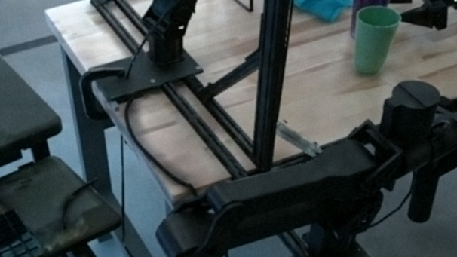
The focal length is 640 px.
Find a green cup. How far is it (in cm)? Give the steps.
Pixel: (368, 36)
Opposite edges: (374, 75), (379, 6)
Size in the image = √((379 − 374)² + (75 − 6)²) = 69 px
Actual size ≈ 13.8 cm
Depth = focal length × actual size / size in the image = 640 × 13.8 / 69 = 128.0 cm
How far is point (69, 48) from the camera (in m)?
1.51
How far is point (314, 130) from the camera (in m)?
1.24
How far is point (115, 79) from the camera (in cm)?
135.4
